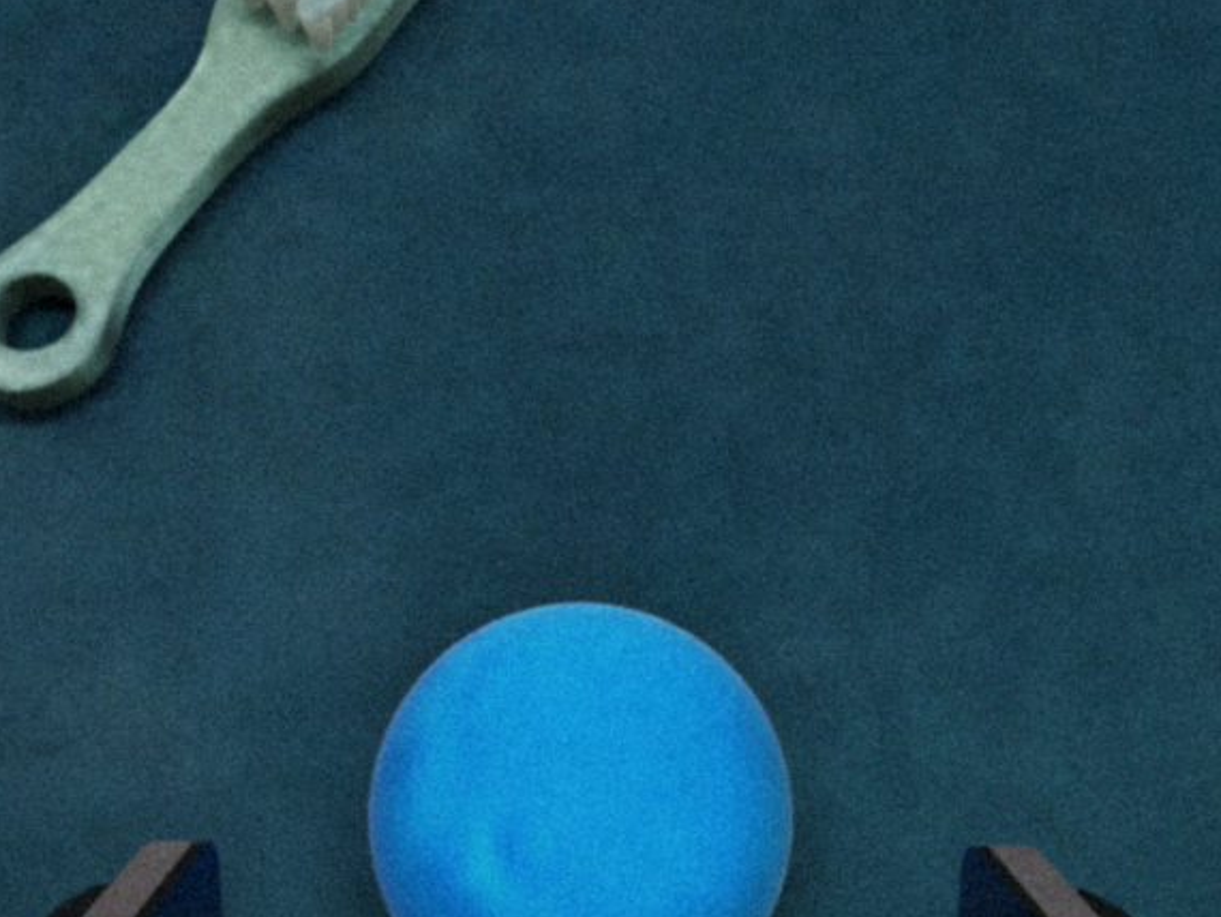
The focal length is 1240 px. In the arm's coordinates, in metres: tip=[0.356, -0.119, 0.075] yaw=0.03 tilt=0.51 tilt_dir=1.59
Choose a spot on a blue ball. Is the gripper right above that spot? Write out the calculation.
Blue ball: at (536, 798)
Going straight down, the gripper lands at: (588, 904)
Error right in the picture ≈ -0.007 m
Error up in the picture ≈ 0.012 m
Picture right, in the arm's axes = (cos(yaw), sin(yaw)) = (cos(0.03), sin(0.03)) = (1.000, 0.030)
Picture up, in the arm's axes = (-sin(yaw), cos(yaw)) = (-0.030, 1.000)
Move = error right * picture right + error up * picture up = -0.007 * (1.000, 0.030) + 0.012 * (-0.030, 1.000) = (-0.007, 0.012) m
Goal = tip + move = (0.356, -0.119) + (-0.007, 0.012) = (0.349, -0.107) m
Length of the move = sqrt((-0.007)^2 + 0.012^2) = 0.014 m
Lined up (within 0.02 m)? 0.014 < 0.02, so yes
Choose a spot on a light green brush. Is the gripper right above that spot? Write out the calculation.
Light green brush: at (101, 236)
Going straight down, the gripper lands at: (588, 904)
Error right in the picture ≈ -0.096 m
Error up in the picture ≈ 0.131 m
Picture right, in the arm's axes = (cos(yaw), sin(yaw)) = (cos(0.03), sin(0.03)) = (1.000, 0.030)
Picture up, in the arm's axes = (-sin(yaw), cos(yaw)) = (-0.030, 1.000)
Move = error right * picture right + error up * picture up = -0.096 * (1.000, 0.030) + 0.131 * (-0.030, 1.000) = (-0.100, 0.128) m
Goal = tip + move = (0.356, -0.119) + (-0.100, 0.128) = (0.256, 0.009) m
Length of the move = sqrt((-0.100)^2 + 0.128^2) = 0.162 m
Lined up (within 0.02 m)? 0.162 >= 0.02, so no
